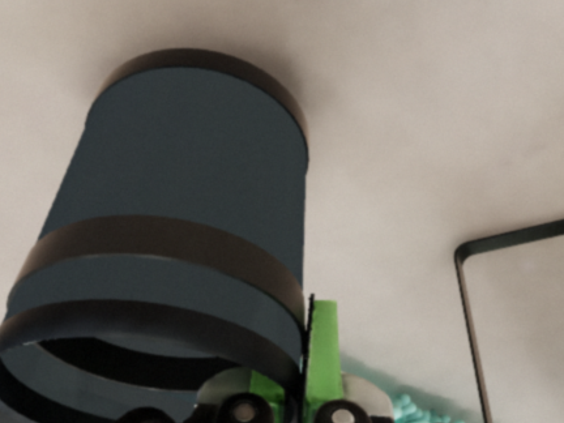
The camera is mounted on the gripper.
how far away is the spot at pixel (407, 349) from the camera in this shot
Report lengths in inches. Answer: 14.8
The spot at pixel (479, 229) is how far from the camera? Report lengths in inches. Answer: 10.4
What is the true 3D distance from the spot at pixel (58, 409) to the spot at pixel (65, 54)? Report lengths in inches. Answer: 4.8
